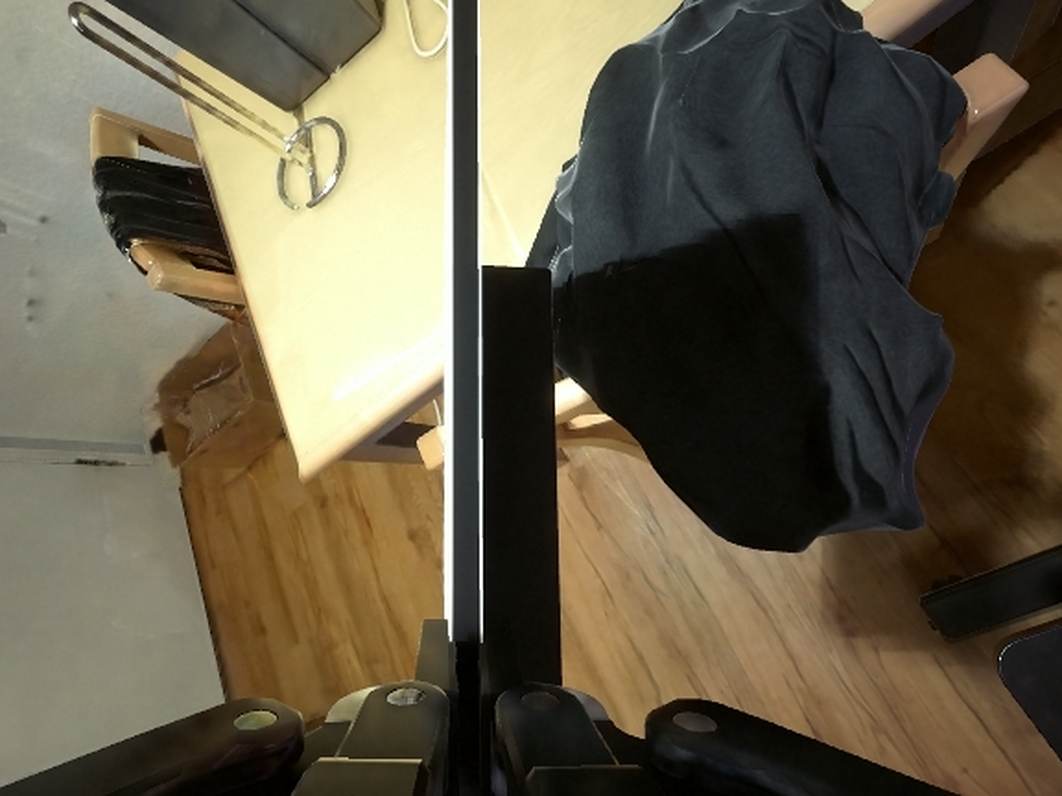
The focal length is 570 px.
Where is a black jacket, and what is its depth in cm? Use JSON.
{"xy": [764, 153], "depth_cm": 29.0}
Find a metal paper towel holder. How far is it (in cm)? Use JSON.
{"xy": [220, 96], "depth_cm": 68.8}
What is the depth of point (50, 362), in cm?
166.6
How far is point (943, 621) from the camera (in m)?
0.891
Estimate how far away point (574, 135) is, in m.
0.582
